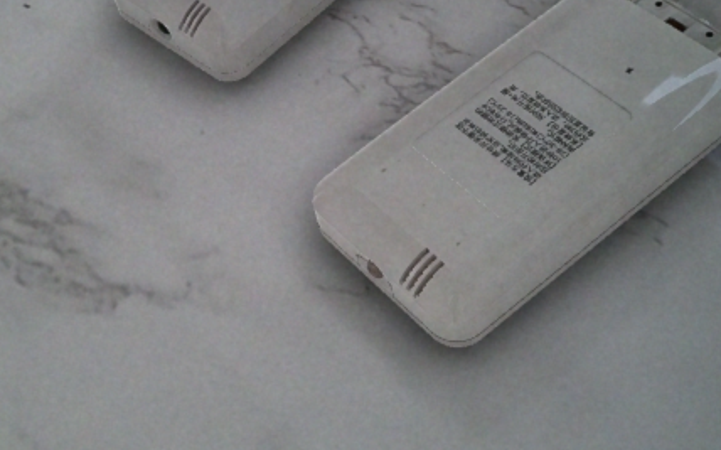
Point (27, 432) to point (174, 289), how far in centimetres? Just the number.
=> 4.9
Find the distance between point (174, 289) and the camera. (Unit: centimetres) Just the number.
=> 31.7
Which is closer to where the photo was taken from, point (194, 122) or point (384, 265)?
=> point (384, 265)
How far back from the lens is point (27, 432) in centimetres? Just the number.
=> 29.9
Estimate depth: point (327, 391). (Unit: centimetres) Just the number.
=> 29.4
